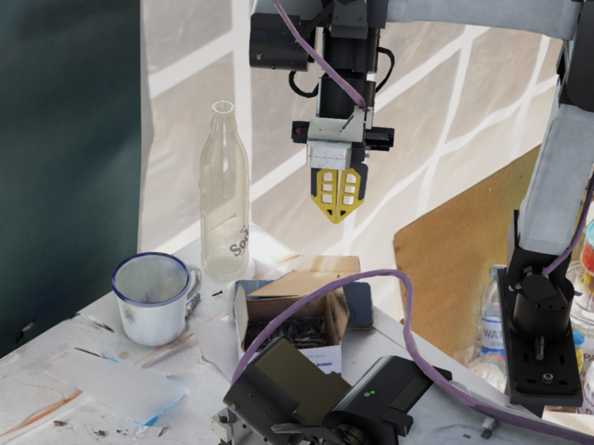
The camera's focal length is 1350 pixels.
Relative to the camera, point (568, 33) sits at a depth of 128 centimeters.
As far as I can tell, point (480, 441) is 88 centimeters from the camera.
The clear glass bottle located at (221, 252) has a depth from the camera of 160 centimeters.
The white enamel mug located at (159, 320) appears at a camera distance of 152 centimeters.
Point (292, 11) sits 132 centimeters from the camera.
Seen from the camera, point (312, 418) lies at a depth of 98 centimeters.
The white enamel mug located at (159, 320) and the clear glass bottle located at (221, 252) are 13 centimeters apart.
